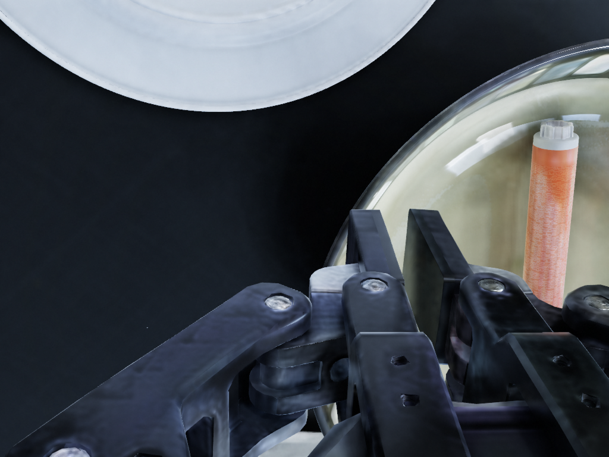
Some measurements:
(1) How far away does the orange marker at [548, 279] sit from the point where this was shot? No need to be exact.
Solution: 26 cm
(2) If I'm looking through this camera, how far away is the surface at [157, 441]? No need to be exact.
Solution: 9 cm
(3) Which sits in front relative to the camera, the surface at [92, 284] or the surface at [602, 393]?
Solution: The surface at [602, 393]
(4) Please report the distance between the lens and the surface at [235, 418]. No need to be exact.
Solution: 12 cm
